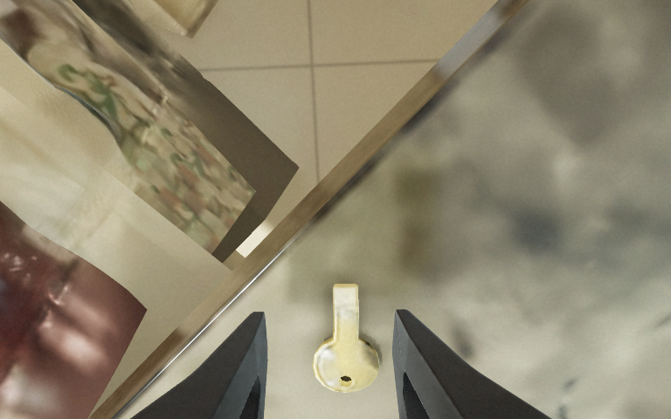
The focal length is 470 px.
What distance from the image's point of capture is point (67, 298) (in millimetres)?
398

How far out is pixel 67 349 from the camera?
0.376 m

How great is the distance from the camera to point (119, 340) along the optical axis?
0.420 meters

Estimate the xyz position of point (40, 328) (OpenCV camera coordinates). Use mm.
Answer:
(-231, 93, 368)

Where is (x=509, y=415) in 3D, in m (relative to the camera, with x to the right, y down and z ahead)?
(0.024, 0.028, 0.064)

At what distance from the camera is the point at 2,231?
1.228 ft

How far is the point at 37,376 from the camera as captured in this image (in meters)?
0.351

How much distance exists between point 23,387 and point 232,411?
0.352 metres

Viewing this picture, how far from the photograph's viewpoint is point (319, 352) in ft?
0.428

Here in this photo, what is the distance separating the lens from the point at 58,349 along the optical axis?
37.0 centimetres

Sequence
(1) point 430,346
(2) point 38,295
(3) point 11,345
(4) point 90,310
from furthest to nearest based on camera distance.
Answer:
(4) point 90,310 → (2) point 38,295 → (3) point 11,345 → (1) point 430,346

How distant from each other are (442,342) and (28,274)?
1.273 feet

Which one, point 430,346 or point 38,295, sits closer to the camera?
point 430,346

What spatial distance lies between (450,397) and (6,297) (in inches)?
15.56

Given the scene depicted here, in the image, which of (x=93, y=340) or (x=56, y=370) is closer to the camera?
(x=56, y=370)

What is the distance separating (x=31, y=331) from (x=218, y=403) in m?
0.371

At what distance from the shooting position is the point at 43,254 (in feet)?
1.329
